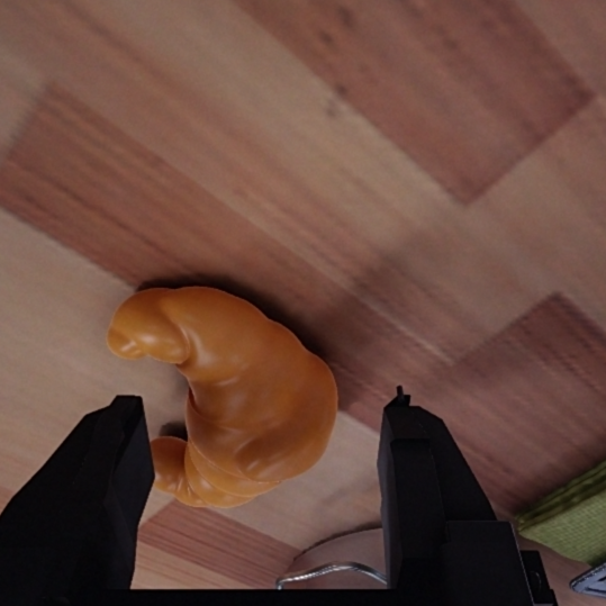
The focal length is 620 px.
* **3D distance between the orange croissant near 277,437 and pixel 412,99:** 7 centimetres
* **pixel 26,144 to pixel 550,412 straight line:** 13 centimetres
* **distance camera to the orange croissant near 277,437:** 13 centimetres
